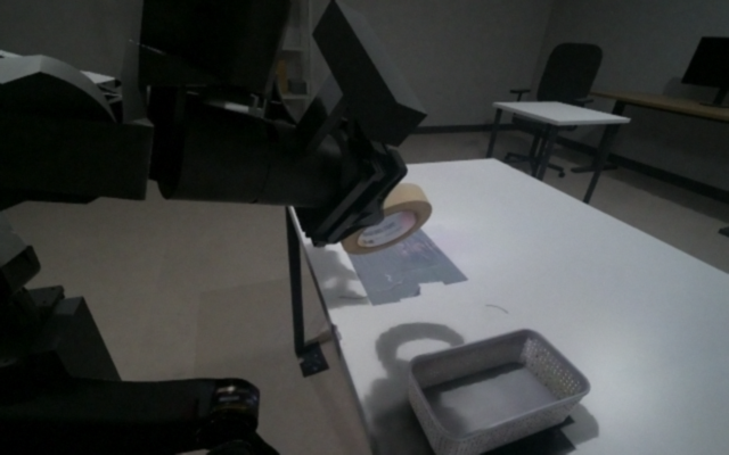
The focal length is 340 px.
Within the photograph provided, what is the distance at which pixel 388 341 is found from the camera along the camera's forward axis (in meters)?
0.476

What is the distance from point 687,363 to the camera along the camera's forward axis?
469 millimetres

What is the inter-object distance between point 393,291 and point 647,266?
520 mm

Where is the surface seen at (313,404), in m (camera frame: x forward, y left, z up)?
(1.186, 0.176, -0.613)

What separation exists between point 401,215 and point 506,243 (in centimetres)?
39.6

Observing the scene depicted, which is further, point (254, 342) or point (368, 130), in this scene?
point (254, 342)

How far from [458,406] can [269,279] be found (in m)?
1.498

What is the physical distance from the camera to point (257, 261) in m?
1.898

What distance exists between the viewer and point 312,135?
0.705ft

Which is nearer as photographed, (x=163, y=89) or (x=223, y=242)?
(x=163, y=89)

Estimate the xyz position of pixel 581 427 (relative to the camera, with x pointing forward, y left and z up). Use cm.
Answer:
(38.3, -24.3, -22.4)

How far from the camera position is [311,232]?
26.8cm

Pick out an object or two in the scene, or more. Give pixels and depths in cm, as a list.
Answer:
- small grey container [453,394]: 40.7 cm

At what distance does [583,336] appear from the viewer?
504mm

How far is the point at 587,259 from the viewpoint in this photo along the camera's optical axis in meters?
0.685

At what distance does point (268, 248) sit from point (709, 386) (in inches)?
73.57

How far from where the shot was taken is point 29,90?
12.8 centimetres

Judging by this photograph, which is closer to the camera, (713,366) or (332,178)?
(332,178)
